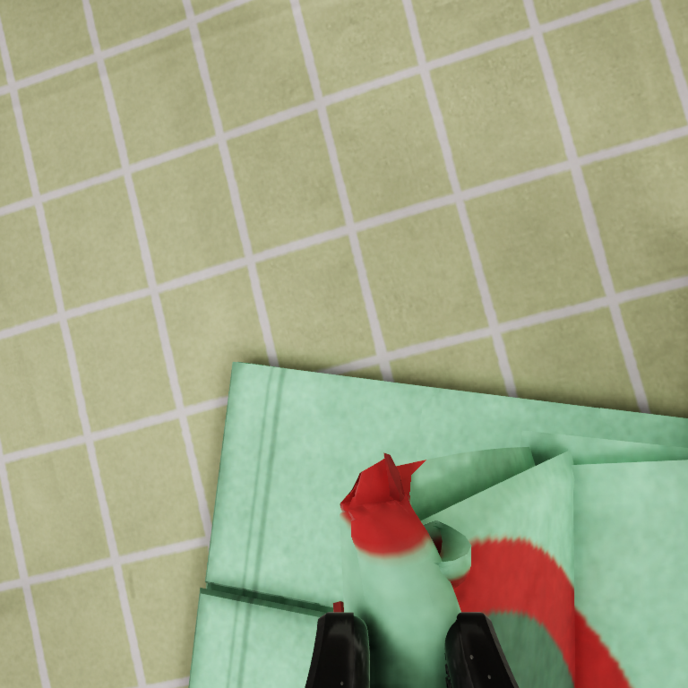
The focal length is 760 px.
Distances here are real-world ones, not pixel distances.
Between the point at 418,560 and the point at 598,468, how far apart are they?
0.077m

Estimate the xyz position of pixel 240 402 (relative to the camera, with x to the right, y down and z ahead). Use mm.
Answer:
(-36, 20, 263)

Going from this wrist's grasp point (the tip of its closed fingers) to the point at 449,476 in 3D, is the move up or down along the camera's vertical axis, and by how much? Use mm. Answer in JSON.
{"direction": "up", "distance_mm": 21}

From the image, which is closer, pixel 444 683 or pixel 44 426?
pixel 444 683

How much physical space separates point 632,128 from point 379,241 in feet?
0.299

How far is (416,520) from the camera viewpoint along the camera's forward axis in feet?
0.372

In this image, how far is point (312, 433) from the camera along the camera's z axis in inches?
10.13

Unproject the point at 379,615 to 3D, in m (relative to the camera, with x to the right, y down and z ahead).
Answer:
(0.005, 0.038, 0.106)

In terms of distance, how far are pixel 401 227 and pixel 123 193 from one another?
0.107m

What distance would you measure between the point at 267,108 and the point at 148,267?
0.073 meters

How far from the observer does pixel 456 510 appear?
13.2cm

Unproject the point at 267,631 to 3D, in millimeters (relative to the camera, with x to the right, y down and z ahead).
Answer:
(-26, 97, 256)

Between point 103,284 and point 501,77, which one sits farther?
point 103,284

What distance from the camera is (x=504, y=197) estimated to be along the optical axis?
0.841ft

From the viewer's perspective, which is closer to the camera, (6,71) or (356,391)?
(356,391)

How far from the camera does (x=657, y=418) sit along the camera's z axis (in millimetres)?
236

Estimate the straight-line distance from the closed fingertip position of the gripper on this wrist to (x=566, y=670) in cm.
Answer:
7.0

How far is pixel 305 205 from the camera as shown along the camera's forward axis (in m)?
0.270

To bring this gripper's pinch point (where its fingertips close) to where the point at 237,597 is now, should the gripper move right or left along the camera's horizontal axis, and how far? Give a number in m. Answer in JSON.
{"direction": "left", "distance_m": 0.045}

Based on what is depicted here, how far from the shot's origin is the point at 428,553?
10.9 cm

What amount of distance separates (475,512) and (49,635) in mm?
216

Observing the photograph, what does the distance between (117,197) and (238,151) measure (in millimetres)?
50

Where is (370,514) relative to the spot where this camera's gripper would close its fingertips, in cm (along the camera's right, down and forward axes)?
(-0.5, -2.0, 0.2)

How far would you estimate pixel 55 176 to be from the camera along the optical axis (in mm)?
291

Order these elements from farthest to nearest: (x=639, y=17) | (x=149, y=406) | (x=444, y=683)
(x=149, y=406), (x=639, y=17), (x=444, y=683)

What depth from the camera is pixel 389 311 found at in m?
0.263

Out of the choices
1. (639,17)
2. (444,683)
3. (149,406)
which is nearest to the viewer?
(444,683)
